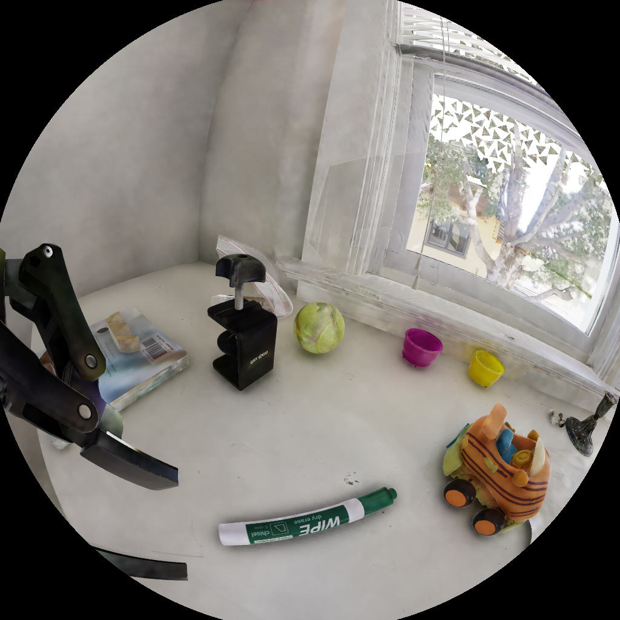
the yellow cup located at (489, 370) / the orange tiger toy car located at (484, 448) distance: 6 inches
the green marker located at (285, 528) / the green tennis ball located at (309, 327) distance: 8 inches
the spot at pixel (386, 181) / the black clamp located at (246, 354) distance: 13 inches
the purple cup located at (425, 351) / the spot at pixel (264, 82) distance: 24 inches
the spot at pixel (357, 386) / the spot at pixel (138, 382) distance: 9 inches
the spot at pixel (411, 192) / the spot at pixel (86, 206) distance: 23 inches
